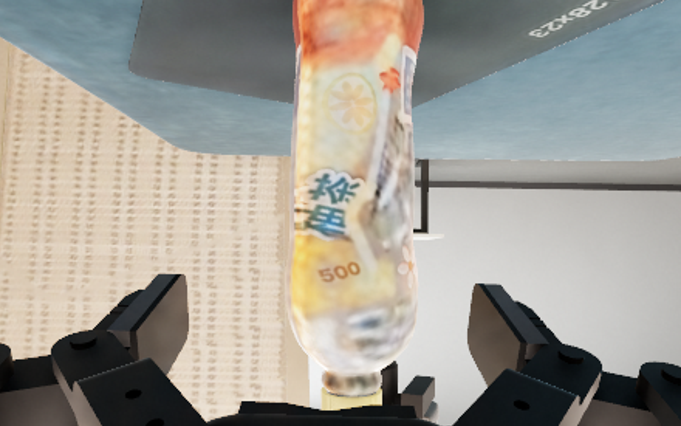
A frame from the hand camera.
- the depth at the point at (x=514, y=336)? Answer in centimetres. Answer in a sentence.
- The point at (x=514, y=336) has a depth from the camera of 11.1 cm.
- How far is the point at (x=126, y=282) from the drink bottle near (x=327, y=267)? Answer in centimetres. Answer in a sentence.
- The distance of the point at (x=126, y=282) from the drink bottle near (x=327, y=267) is about 62.1 cm.
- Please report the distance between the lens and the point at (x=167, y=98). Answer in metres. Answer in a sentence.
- From where the picture was taken, the point at (x=167, y=98) is about 0.456 m away.
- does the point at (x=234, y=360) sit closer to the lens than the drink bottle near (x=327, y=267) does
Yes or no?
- No
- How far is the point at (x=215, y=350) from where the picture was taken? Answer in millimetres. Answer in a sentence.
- The z-distance from the camera to the point at (x=215, y=350) is 726 mm.
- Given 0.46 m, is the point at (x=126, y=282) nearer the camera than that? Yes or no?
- No
